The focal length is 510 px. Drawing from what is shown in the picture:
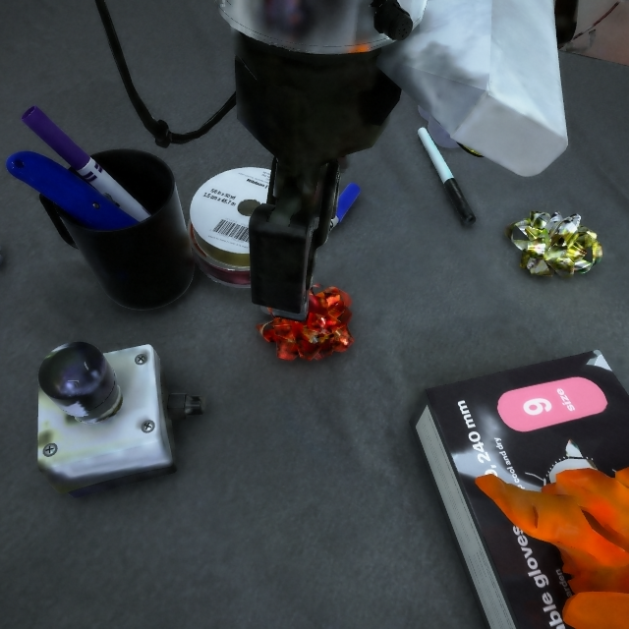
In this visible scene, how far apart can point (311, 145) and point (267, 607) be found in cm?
27.4

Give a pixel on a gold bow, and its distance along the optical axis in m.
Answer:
(553, 238), 0.469 m

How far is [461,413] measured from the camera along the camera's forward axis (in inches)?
12.83

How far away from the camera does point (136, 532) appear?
0.337 meters

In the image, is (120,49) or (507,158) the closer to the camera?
(507,158)

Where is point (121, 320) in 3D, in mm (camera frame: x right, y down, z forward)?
(-159, 5, 424)

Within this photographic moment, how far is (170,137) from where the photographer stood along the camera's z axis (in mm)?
270

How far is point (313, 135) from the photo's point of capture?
0.224m

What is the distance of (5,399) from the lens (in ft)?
1.261

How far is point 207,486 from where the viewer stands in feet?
1.154

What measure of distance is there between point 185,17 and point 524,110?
2.141 feet

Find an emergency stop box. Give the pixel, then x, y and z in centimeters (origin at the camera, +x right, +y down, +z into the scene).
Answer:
(112, 437), at (-12.2, 7.5, 31.2)

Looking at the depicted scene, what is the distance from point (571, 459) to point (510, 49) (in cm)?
23.3

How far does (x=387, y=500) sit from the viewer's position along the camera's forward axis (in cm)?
35.0

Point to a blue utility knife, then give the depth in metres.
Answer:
(23, 167), 0.339 metres

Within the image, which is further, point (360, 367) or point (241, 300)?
point (241, 300)

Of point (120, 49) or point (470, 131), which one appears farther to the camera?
point (120, 49)

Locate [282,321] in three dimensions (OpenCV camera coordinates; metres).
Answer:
(-0.024, 0.006, 0.390)

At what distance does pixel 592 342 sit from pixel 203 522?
333 mm

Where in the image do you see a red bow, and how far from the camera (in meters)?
(328, 327), 0.391 meters

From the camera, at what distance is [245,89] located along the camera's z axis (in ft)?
0.748
